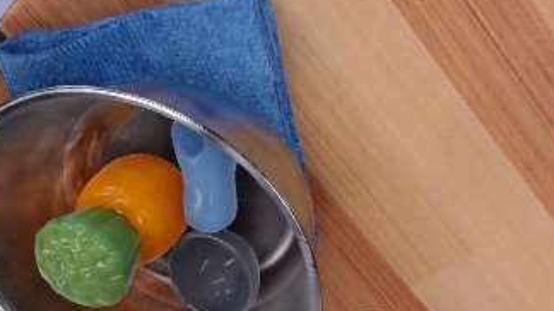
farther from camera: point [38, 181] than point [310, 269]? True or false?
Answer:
true
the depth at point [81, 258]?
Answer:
13.1 cm
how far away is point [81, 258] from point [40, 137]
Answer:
4.4 cm
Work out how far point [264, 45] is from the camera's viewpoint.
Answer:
14.0 cm
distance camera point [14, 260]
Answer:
15.7 cm
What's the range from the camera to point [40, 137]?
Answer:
14.6 cm
